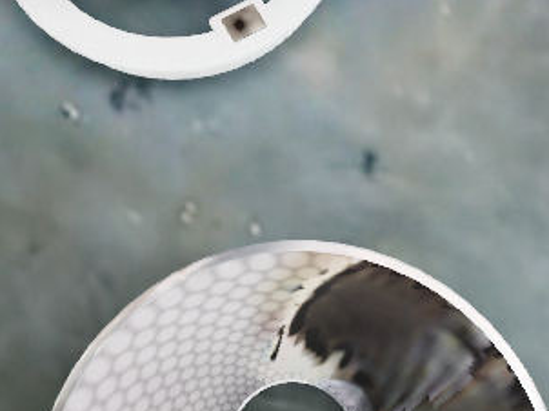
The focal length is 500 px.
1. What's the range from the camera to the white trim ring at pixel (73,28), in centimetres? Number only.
12.8
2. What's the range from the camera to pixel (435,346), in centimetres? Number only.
8.1
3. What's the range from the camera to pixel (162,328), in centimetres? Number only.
7.9
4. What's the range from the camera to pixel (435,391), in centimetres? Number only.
8.6
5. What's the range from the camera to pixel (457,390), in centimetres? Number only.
8.1
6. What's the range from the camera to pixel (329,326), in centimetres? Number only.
9.5
